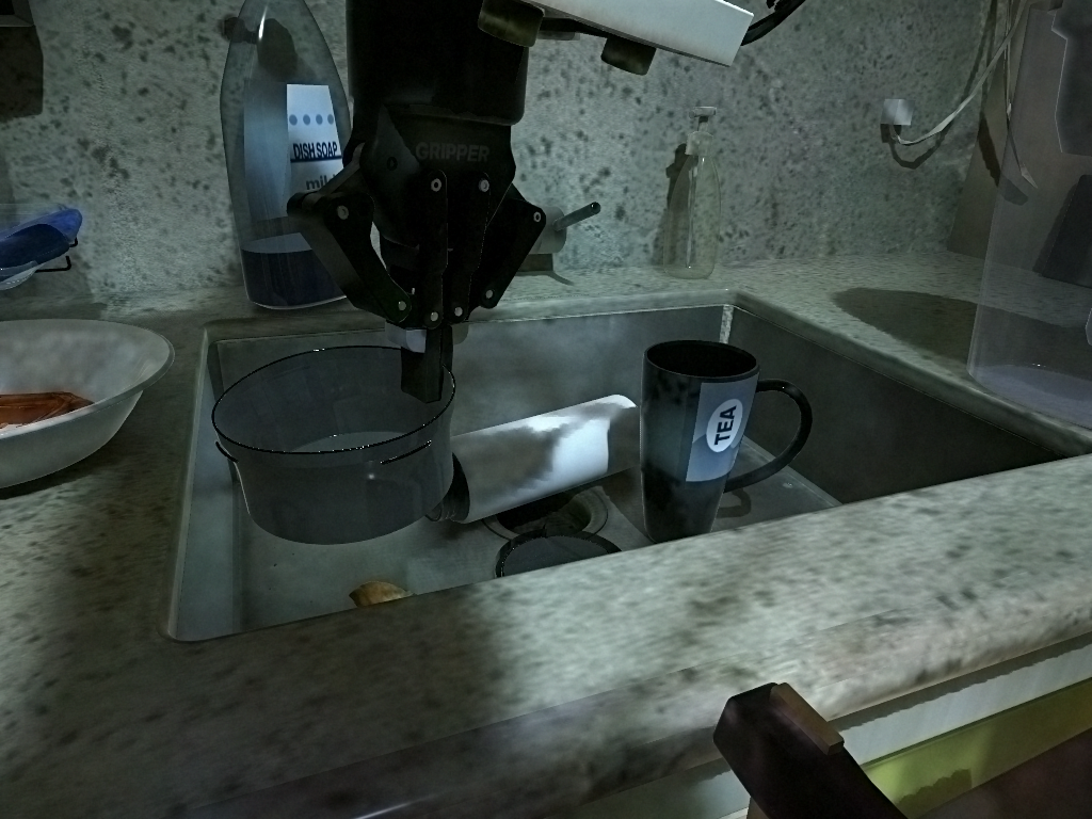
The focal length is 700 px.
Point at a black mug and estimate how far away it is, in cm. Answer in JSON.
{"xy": [703, 381], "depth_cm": 50.5}
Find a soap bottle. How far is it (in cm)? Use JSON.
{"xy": [689, 212], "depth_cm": 75.7}
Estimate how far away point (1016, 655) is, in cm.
29.1
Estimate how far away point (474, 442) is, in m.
0.589
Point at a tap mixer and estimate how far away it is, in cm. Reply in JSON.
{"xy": [553, 238], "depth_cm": 73.2}
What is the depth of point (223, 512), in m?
0.527
